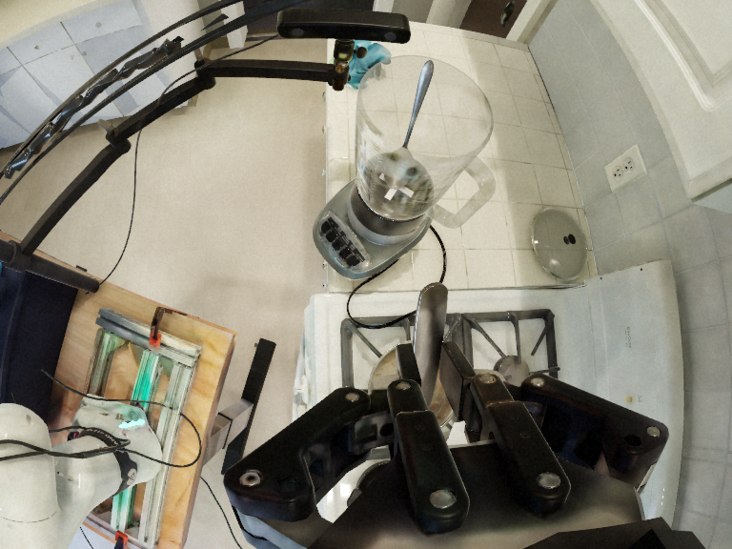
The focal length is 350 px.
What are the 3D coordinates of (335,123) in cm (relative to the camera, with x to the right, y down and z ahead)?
(-6.7, -32.6, 70.9)

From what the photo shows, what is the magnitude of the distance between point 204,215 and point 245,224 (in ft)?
0.718

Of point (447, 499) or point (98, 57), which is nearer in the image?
point (447, 499)

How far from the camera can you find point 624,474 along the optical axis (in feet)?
0.230

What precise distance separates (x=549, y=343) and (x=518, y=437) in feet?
2.307

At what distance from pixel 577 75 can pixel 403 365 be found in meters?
0.944

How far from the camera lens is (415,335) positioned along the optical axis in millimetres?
154

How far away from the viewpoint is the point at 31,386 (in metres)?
0.486

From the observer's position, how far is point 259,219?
1586 millimetres

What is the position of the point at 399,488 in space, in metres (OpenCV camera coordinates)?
(0.008, 0.052, 0.075)

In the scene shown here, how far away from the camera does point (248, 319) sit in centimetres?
148.1

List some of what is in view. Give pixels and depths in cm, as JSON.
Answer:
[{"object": "glass pot lid", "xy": [569, 254], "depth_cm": 68.1}, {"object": "burner grate", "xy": [345, 347], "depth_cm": 61.2}, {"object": "blender", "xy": [329, 231], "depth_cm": 57.0}, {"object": "metal spoon", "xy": [425, 83], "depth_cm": 35.3}]

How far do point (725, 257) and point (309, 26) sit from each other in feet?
2.389

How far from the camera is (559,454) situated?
0.101m

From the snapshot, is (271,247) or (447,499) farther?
(271,247)

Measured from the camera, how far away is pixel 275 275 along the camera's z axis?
1539 millimetres

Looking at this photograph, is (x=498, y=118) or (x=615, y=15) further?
(x=498, y=118)

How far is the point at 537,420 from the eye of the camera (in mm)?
111
